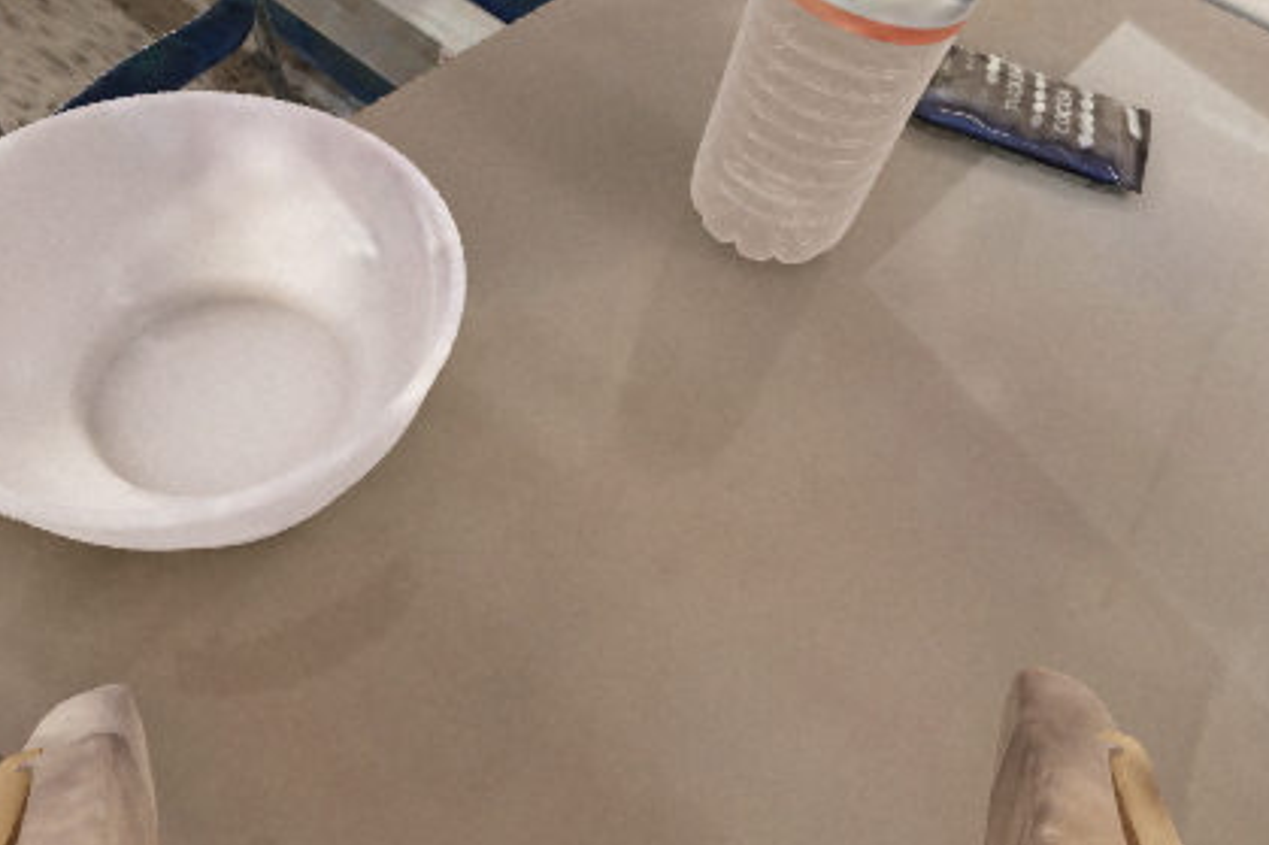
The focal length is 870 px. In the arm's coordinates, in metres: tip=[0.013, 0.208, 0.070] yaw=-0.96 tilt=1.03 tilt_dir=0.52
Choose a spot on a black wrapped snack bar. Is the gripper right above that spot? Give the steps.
Black wrapped snack bar: at (1003, 92)
Spot straight below the gripper: (533, 780)
Offset right in the image ≈ 0.195 m
Offset up in the image ≈ 0.281 m
Image right, in the arm's axes = (cos(yaw), sin(yaw)) = (cos(-0.96), sin(-0.96)) = (0.574, -0.819)
Image up, in the arm's axes = (-sin(yaw), cos(yaw)) = (0.819, 0.574)
Move = offset right × image right + offset up × image up = 0.195 × (0.574, -0.819) + 0.281 × (0.819, 0.574) = (0.342, 0.002) m
Goal = tip + move = (0.013, 0.208) + (0.342, 0.002) = (0.355, 0.210) m
Length of the move = √(0.342² + 0.002²) = 0.342 m
Lined up (within 0.02 m)? 0.342 ≥ 0.02, so no
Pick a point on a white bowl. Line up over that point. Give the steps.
White bowl: at (104, 246)
Spot straight below the gripper: (533, 780)
Offset right in the image ≈ -0.130 m
Offset up in the image ≈ 0.128 m
Image right, in the arm's axes = (cos(yaw), sin(yaw)) = (cos(-0.96), sin(-0.96)) = (0.574, -0.819)
Image up, in the arm's axes = (-sin(yaw), cos(yaw)) = (0.819, 0.574)
Move = offset right × image right + offset up × image up = -0.130 × (0.574, -0.819) + 0.128 × (0.819, 0.574) = (0.030, 0.180) m
Goal = tip + move = (0.013, 0.208) + (0.030, 0.180) = (0.043, 0.388) m
Length of the move = √(0.030² + 0.180²) = 0.182 m
Lined up to begin with (within 0.02 m)? 0.182 ≥ 0.02, so no
